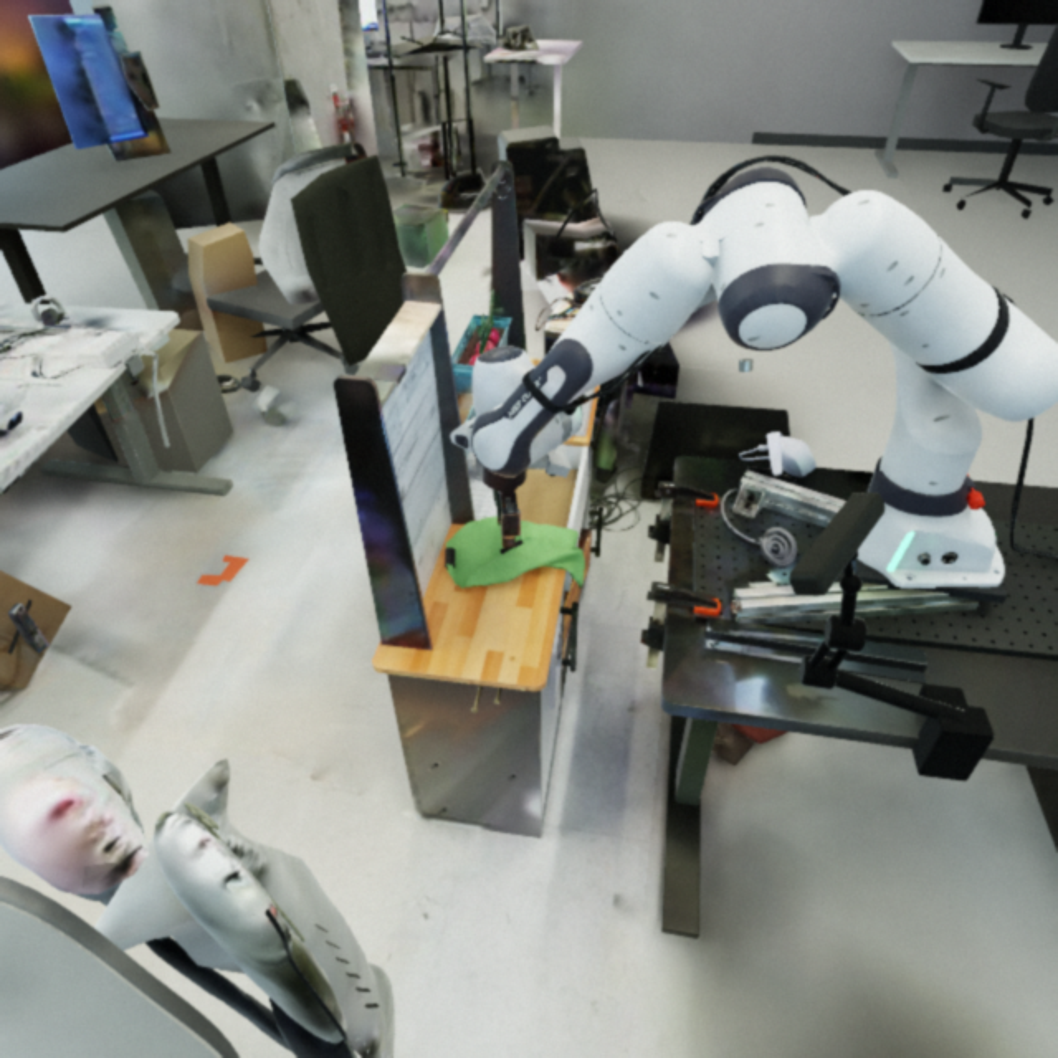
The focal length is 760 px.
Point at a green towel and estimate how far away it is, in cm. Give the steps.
Pixel: (539, 548)
Opposite edges: (445, 552), (583, 552)
Size in the image = 583 - 445 = 138 px
Real size: about 26.4 cm
Distance = focal length * real size / size in the image = 760 * 26.4 / 138 = 145.4 cm
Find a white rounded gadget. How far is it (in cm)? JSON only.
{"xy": [795, 458], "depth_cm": 136.4}
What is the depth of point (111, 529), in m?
2.435
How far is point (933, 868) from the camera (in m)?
1.557
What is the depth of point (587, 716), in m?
1.857
